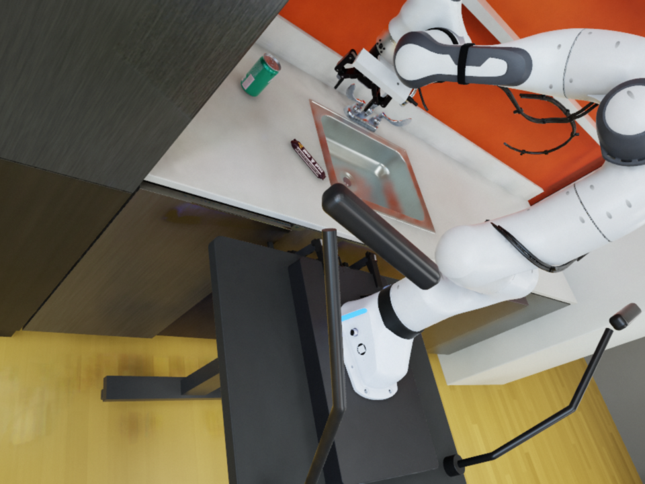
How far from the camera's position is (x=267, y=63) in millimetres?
1167

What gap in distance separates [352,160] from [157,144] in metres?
0.948

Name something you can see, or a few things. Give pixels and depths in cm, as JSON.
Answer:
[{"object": "dark wrapped candy bar", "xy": [310, 162], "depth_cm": 124.4}, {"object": "can", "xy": [259, 80], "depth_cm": 118.7}]

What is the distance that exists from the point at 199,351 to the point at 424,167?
43.11 inches

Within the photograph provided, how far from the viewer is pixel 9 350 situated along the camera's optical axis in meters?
1.358

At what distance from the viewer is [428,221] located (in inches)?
62.98

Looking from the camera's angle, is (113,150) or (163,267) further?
(163,267)

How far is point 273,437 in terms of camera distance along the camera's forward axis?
831 mm

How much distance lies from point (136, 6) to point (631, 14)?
1.691m

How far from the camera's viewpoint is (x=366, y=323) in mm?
978

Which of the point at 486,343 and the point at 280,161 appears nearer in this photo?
the point at 280,161

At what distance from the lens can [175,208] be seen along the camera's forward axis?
3.174 feet

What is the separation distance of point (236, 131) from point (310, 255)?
1.262 ft

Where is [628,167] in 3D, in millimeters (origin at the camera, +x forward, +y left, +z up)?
(695, -450, 110)

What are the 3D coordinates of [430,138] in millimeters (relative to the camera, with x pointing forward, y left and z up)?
(1935, -440, 423)

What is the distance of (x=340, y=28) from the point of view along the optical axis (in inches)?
55.84

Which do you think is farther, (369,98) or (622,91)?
(369,98)

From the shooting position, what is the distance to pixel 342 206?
47.5 centimetres
